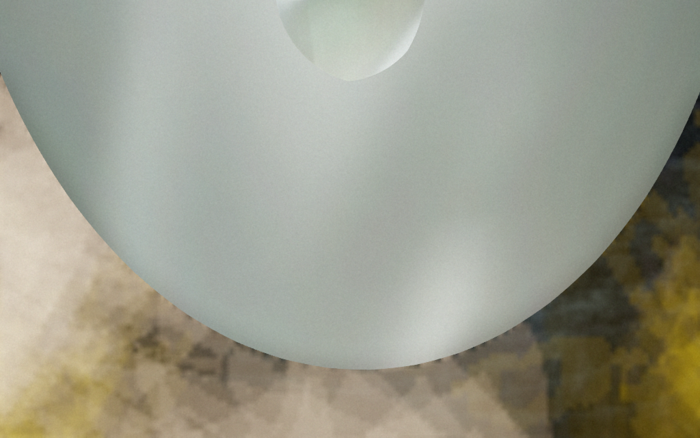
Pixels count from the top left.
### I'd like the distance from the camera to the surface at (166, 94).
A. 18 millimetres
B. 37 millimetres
A

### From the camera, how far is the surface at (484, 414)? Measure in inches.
0.7 inches

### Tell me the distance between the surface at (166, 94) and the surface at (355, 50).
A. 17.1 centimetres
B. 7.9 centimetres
B

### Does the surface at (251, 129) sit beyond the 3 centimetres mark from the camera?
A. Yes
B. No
B

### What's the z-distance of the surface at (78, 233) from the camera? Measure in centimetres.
1.6 centimetres

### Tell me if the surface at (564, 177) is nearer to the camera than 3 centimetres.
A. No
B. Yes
B

